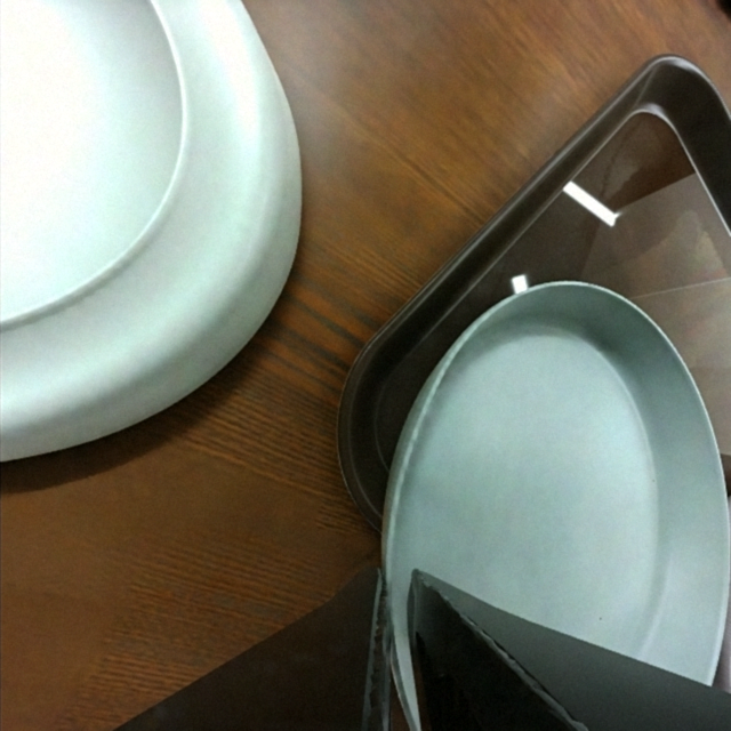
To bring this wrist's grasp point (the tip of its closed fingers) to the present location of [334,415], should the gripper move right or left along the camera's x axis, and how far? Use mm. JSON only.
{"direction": "left", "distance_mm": 20}

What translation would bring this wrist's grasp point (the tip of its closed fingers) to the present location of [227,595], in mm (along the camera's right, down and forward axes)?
(-56, 19, 22)

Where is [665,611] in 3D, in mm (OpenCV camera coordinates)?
(145, 119, 131)

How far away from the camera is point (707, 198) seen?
0.568 ft

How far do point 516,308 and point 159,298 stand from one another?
12.1 cm

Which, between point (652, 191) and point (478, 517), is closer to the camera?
point (478, 517)

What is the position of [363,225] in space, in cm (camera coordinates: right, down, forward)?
(-0.1, -5.7, 11.1)

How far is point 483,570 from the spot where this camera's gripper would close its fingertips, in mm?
49

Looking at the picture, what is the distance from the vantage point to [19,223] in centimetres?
6.3

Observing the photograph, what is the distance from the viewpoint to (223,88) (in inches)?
2.97

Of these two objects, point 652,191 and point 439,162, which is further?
point 652,191

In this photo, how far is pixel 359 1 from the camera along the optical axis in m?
0.111

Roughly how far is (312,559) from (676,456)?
0.192 m

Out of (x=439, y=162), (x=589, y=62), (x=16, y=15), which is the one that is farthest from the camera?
(x=589, y=62)

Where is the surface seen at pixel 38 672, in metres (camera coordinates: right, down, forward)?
(-0.097, 0.090, 0.080)

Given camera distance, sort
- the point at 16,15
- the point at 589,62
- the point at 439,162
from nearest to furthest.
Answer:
the point at 16,15, the point at 439,162, the point at 589,62

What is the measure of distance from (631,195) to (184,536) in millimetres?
267

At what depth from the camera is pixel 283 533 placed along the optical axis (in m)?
0.100

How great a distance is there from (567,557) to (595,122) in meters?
0.198

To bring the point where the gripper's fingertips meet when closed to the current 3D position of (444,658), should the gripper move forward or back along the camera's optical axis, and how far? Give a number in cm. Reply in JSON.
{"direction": "back", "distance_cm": 3.3}

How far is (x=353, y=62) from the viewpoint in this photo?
0.362 ft

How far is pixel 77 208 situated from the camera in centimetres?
6.6

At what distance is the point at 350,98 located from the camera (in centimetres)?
11.0

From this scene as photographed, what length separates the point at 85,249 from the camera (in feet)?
0.218

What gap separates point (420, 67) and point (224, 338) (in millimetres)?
144

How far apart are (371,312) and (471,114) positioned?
10.7 centimetres

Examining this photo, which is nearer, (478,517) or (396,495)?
(396,495)
